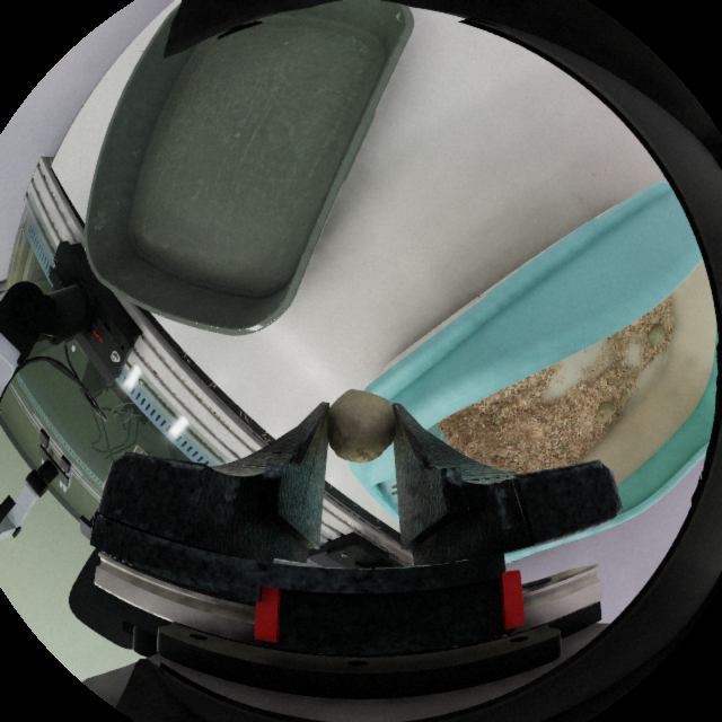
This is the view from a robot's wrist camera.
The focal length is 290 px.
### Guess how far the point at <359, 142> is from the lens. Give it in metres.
Relative to the camera, the point at <359, 142> sits at a depth of 0.166 metres.

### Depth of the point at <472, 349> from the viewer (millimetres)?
The distance from the camera to the point at <472, 349> is 181 millimetres.

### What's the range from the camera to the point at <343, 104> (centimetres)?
From the lens, the point at <343, 104> is about 19.7 centimetres away.

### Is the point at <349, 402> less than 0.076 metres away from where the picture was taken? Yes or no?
No.

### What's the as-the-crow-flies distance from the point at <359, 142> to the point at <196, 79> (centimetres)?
The Euclidean distance from the point at <359, 142> to the point at <196, 79> measures 23.2 centimetres.

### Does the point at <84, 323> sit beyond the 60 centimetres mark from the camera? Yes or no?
No.

